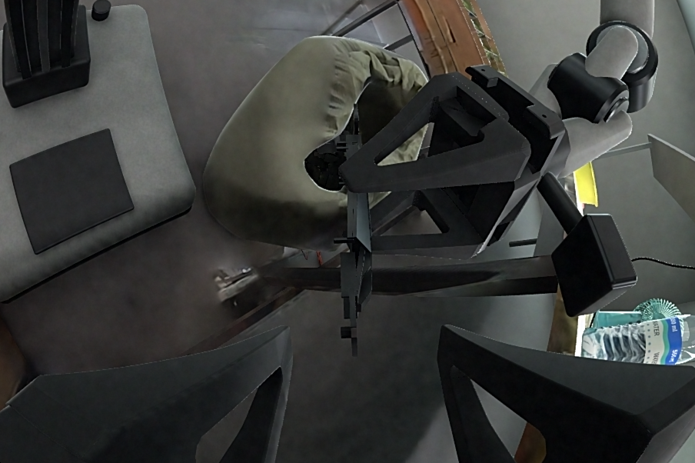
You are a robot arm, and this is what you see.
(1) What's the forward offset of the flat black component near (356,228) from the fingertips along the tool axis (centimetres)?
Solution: approx. 3.0cm
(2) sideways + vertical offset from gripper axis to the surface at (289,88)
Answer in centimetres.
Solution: left: 10.2cm, up: 15.4cm
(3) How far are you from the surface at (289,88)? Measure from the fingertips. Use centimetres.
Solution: approx. 39.9cm
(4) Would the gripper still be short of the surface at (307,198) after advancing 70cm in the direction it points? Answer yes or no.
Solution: no
